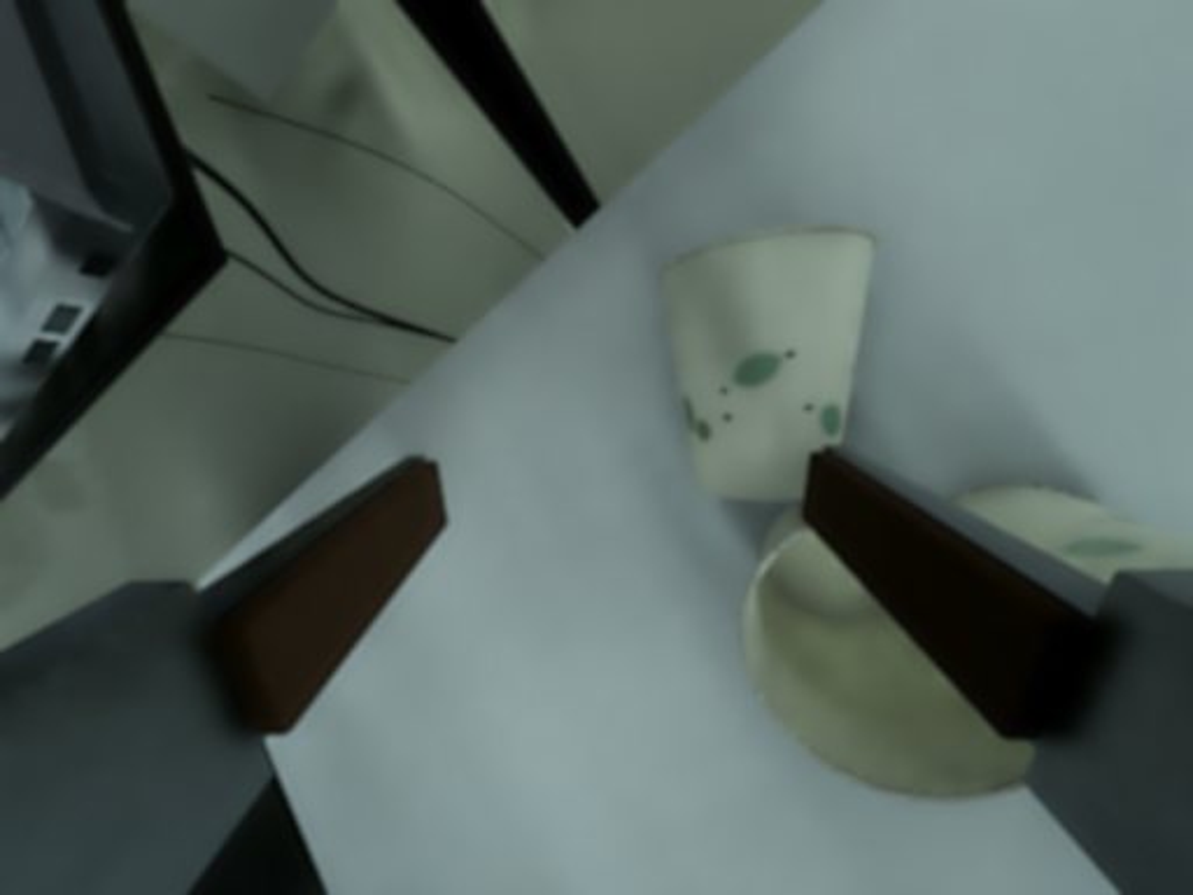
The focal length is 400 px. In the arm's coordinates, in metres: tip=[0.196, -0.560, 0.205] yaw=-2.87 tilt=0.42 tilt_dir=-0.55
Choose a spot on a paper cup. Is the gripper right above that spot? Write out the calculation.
Paper cup: pixel (744, 371)
Going straight down, the gripper lands at: (689, 457)
Error right in the picture ≈ 0.025 m
Error up in the picture ≈ 0.031 m
Picture right, in the arm's axes = (cos(yaw), sin(yaw)) = (cos(-2.87), sin(-2.87)) = (-0.963, -0.268)
Picture up, in the arm's axes = (-sin(yaw), cos(yaw)) = (0.268, -0.963)
Move = error right * picture right + error up * picture up = 0.025 * (-0.963, -0.268) + 0.031 * (0.268, -0.963) = (-0.016, -0.037) m
New position = tip + move = (0.196, -0.560) + (-0.016, -0.037) = (0.180, -0.597) m
Distance to move = sqrt((-0.016)^2 + (-0.037)^2) = 0.040 m
Lined up (within 0.02 m)? 0.040 >= 0.02, so no
